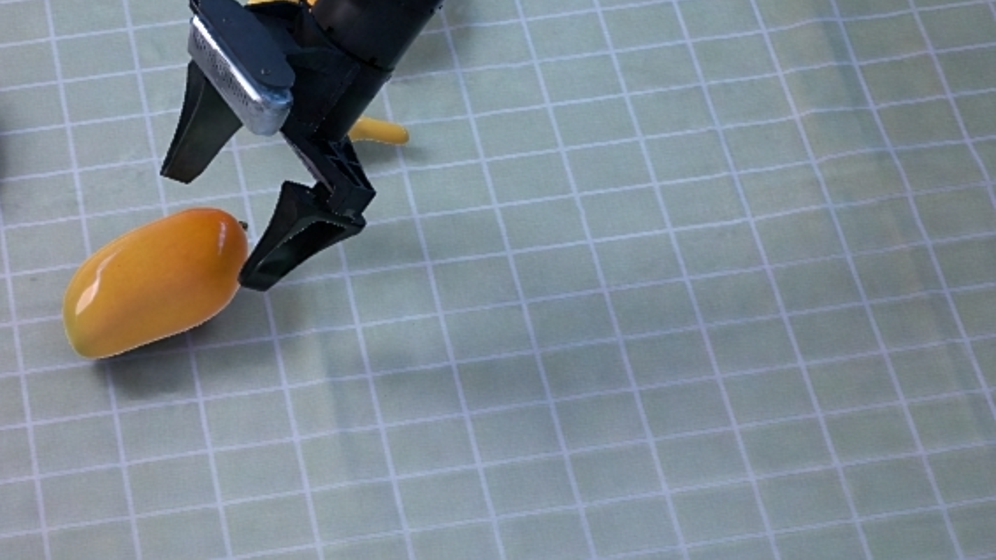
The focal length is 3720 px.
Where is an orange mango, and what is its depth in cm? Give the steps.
Pixel: (101, 304)
Endpoints: (63, 315), (249, 246)
Span in the image = √((249 - 63)² + (315 - 246)²) = 198 px
Physical span ≈ 11.3 cm
Depth = focal length × physical span / span in the image = 3720 × 11.3 / 198 = 212.3 cm
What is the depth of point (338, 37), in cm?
201.0
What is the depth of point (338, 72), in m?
2.010
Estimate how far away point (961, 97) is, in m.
2.229
